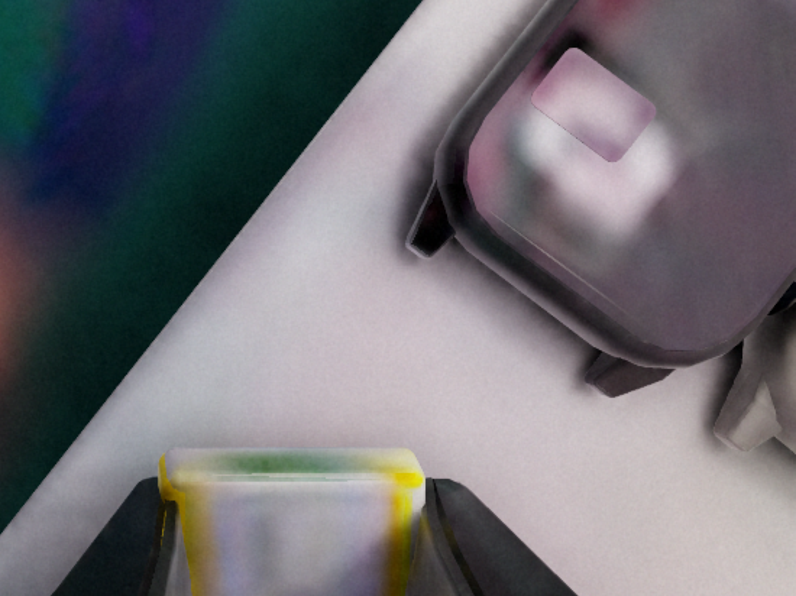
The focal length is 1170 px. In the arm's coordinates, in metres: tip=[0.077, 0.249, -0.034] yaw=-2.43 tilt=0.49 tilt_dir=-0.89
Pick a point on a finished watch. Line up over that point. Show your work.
Finished watch: pixel (669, 182)
Where the gripper would land: (278, 493)
Offset right in the image ~ 0.037 m
Offset up in the image ~ 0.033 m
Image right, in the arm's axes = (cos(yaw), sin(yaw)) = (cos(-2.43), sin(-2.43)) = (-0.757, -0.653)
Image up, in the arm's axes = (-sin(yaw), cos(yaw)) = (0.653, -0.757)
Move = offset right * image right + offset up * image up = 0.037 * (-0.757, -0.653) + 0.033 * (0.653, -0.757) = (-0.006, -0.049) m
Target = tip + move = (0.077, 0.249) + (-0.006, -0.049) = (0.071, 0.200) m
Distance to move = sqrt((-0.006)**2 + (-0.049)**2) = 0.049 m
Already lined up (within 0.02 m)? 0.049 >= 0.02, so no
